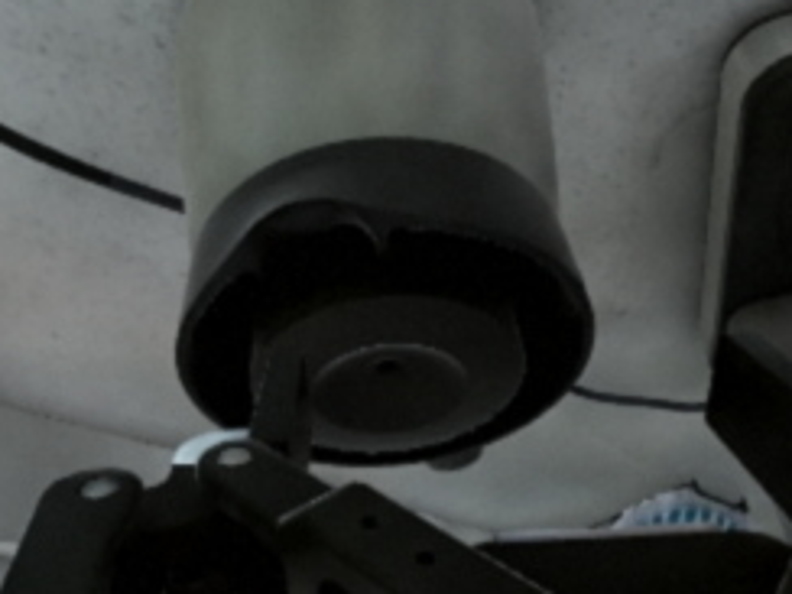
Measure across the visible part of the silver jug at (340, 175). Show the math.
Real span: about 12.3 cm
Edges: (181, 175), (557, 175)
Span in the image = 557 - 181 = 376 px
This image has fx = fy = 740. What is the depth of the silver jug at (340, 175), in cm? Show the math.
Distance = focal length * real span / span in the image = 740 * 12.3 / 376 = 24.2 cm
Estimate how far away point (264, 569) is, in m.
0.112
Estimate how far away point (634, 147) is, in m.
0.391
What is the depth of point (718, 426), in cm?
15.3
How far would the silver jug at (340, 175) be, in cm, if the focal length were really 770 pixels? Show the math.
Distance = focal length * real span / span in the image = 770 * 12.3 / 376 = 25.2 cm
